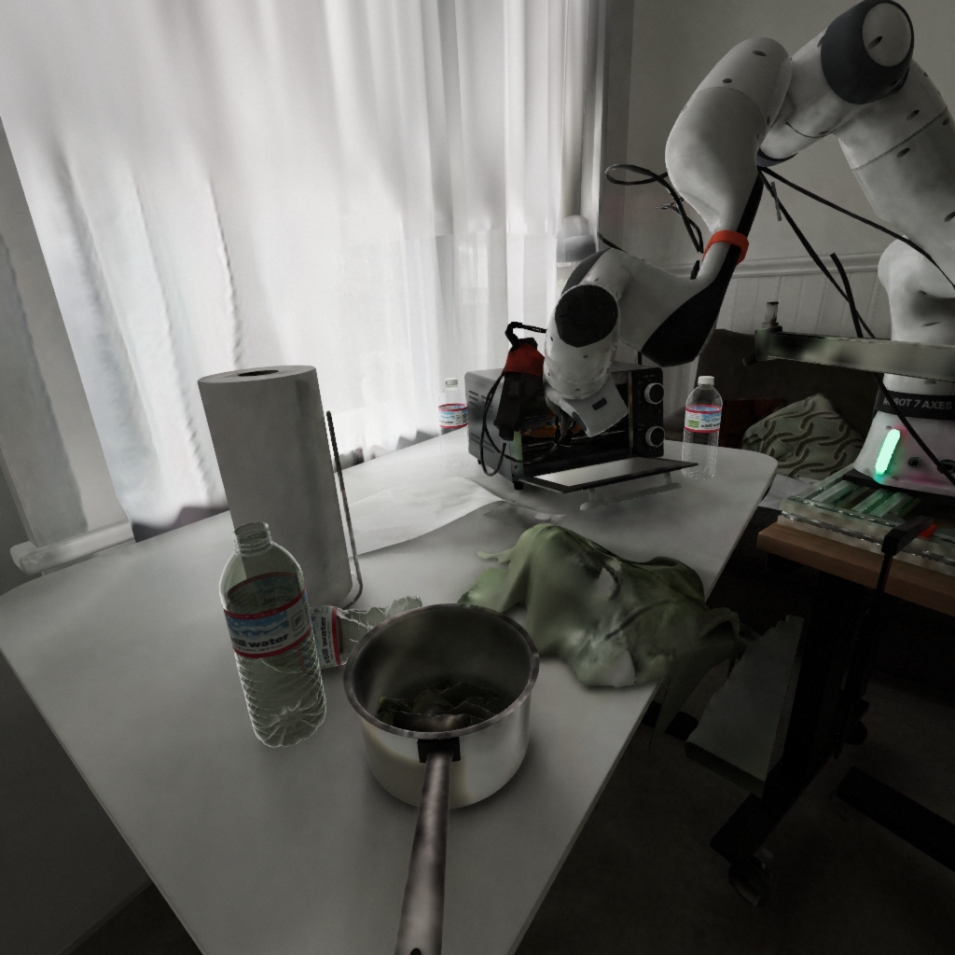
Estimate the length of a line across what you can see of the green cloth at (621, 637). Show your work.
Actual size ≈ 34.5 cm
Endpoints: (478, 578), (783, 705)
Size in pixels = sqrt((783 - 478)^2 + (705 - 578)^2) = 330 px
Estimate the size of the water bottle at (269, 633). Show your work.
Actual size ≈ 19.1 cm
Endpoints: (249, 523), (291, 745)
Size in pixels = sqrt((291 - 249)^2 + (745 - 523)^2) = 226 px
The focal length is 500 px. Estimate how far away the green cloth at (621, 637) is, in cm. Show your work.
Depth = focal length * actual size / size in pixels = 500 * 34.5 / 330 = 52.3 cm
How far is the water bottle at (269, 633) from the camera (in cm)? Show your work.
Depth = focal length * actual size / size in pixels = 500 * 19.1 / 226 = 42.3 cm
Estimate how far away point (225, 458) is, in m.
0.52
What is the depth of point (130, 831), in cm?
36.6
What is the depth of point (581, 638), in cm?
52.3
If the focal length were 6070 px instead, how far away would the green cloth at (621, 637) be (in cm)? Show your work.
Depth = focal length * actual size / size in pixels = 6070 * 34.5 / 330 = 634.6 cm
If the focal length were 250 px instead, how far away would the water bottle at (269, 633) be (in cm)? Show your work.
Depth = focal length * actual size / size in pixels = 250 * 19.1 / 226 = 21.1 cm
